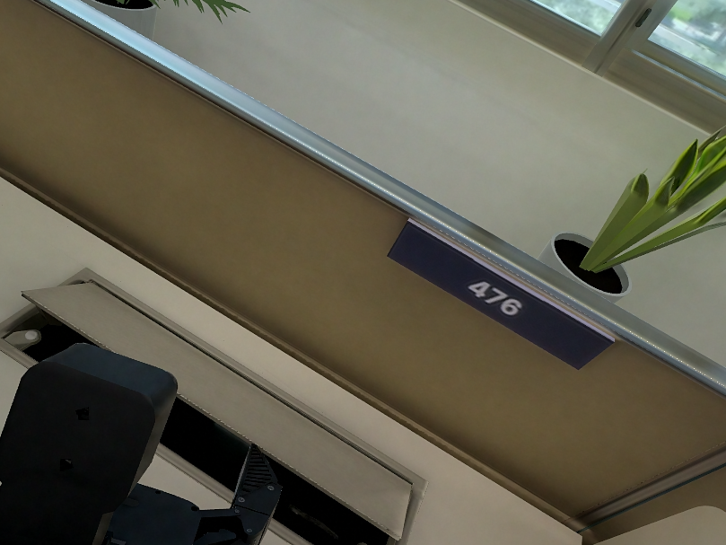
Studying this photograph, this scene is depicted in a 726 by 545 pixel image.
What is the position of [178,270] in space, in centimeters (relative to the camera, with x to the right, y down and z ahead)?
(-25.8, -0.2, 64.5)

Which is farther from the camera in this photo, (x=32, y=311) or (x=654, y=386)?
(x=32, y=311)

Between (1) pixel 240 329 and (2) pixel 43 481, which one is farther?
(1) pixel 240 329

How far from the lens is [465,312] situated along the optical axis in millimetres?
492

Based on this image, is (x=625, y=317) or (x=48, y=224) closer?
(x=625, y=317)

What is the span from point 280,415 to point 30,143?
49.4 centimetres

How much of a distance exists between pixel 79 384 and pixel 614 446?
0.534 metres

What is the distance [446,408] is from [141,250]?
467 millimetres

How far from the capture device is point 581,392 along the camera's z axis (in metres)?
0.492

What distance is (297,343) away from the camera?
0.632 meters

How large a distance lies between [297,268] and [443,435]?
11.56 inches

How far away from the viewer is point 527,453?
577 millimetres

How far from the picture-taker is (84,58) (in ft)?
1.637

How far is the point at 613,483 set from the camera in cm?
54.8

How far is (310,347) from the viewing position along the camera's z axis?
62.6 centimetres

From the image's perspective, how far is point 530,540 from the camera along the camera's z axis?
557 mm

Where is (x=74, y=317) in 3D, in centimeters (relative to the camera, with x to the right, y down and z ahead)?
(-30.9, 4.8, 49.1)
